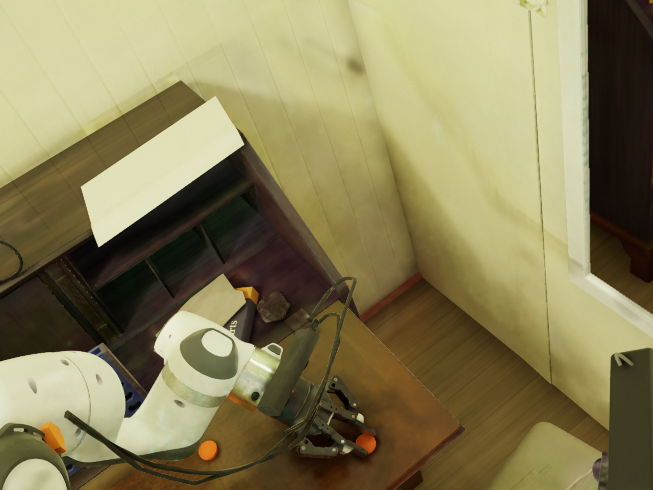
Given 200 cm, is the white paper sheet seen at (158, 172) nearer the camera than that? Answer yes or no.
Yes.
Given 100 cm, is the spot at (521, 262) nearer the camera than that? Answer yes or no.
No.
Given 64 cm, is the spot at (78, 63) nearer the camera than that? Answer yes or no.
No.
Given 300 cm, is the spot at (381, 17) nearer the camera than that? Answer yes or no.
Yes.
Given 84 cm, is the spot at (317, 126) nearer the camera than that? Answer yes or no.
No.
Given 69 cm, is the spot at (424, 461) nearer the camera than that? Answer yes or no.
No.
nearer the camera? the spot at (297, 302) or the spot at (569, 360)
spot at (297, 302)
